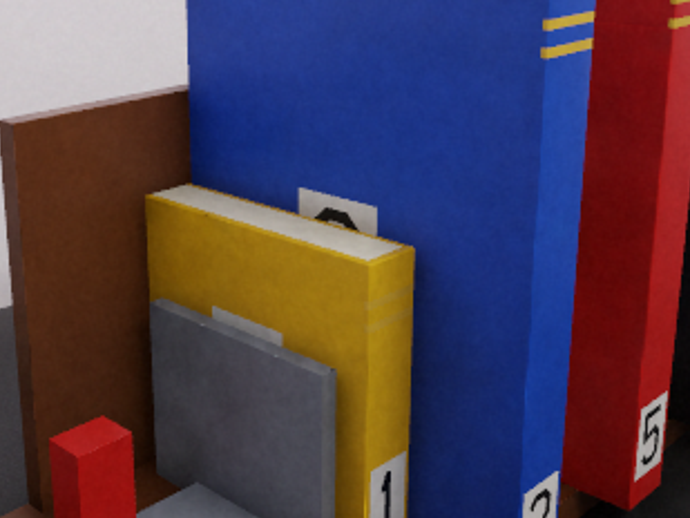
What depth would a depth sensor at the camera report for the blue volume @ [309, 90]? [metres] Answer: approximately 0.364 meters
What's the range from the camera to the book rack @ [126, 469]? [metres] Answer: approximately 0.344 meters
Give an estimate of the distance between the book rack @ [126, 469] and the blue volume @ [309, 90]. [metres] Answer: approximately 0.142 meters
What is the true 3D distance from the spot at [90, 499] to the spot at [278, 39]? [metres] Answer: approximately 0.168 meters
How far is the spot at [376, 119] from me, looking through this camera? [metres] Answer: approximately 0.348 meters
